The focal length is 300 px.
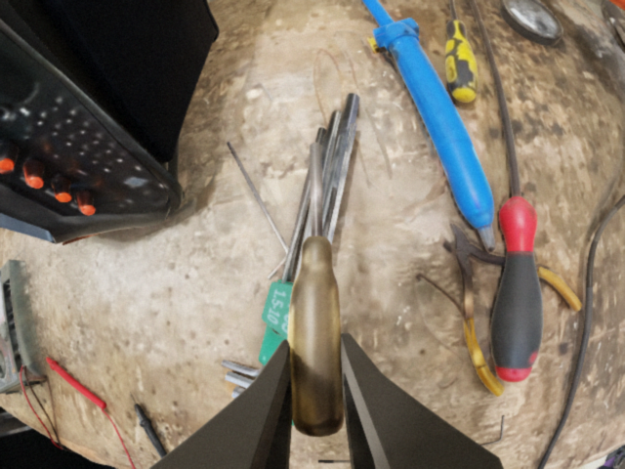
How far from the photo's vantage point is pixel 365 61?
0.224 m

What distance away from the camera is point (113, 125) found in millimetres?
116

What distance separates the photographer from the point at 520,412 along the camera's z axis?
15.1 cm

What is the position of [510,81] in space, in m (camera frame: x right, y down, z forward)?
(0.171, -0.132, 0.197)

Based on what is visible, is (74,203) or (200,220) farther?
(200,220)

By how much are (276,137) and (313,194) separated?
13.3 cm

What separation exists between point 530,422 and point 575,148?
22.0 centimetres

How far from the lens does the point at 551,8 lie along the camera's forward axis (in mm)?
207

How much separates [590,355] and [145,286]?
0.361 m

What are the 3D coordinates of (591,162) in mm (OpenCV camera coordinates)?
(235, -61, 170)

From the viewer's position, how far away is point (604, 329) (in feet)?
0.476

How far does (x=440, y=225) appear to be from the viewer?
188 mm

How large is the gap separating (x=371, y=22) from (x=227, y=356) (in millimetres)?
314

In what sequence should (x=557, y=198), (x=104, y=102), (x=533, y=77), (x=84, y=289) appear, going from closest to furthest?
(x=104, y=102) → (x=557, y=198) → (x=533, y=77) → (x=84, y=289)

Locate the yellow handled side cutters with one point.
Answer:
[468, 288]

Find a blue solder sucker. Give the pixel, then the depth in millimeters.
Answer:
(402, 51), 192 millimeters

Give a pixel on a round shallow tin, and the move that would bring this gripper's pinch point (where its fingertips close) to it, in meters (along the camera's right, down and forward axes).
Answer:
[538,23], offset (0.232, -0.261, 0.083)

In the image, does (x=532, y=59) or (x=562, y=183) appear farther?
(x=532, y=59)

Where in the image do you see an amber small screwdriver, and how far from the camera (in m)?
(319, 356), 0.095 m

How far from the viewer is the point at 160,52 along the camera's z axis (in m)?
0.147

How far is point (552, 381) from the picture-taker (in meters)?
0.149
